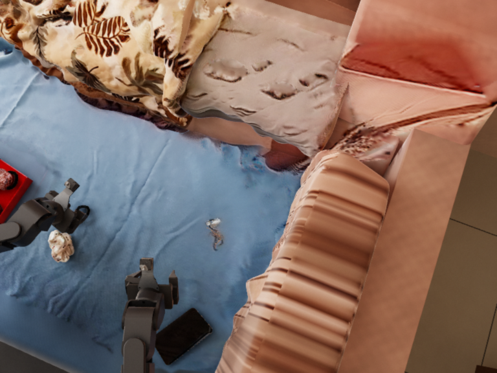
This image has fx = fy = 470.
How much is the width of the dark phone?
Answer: 0.09 metres
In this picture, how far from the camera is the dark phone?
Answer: 1.26 metres
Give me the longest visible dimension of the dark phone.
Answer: 0.15 metres
